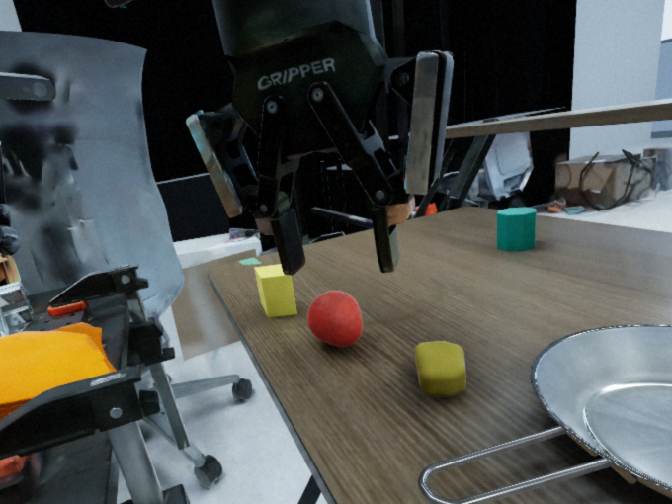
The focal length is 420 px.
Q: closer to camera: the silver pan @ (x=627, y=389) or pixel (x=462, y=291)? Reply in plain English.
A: The silver pan @ (x=627, y=389), it seems.
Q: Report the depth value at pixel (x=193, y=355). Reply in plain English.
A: Pixel (x=193, y=355) sits about 1809 mm away.
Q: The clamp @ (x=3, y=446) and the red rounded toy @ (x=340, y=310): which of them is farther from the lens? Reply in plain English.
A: I think the red rounded toy.
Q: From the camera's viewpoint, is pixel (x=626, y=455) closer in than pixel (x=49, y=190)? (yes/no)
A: Yes.
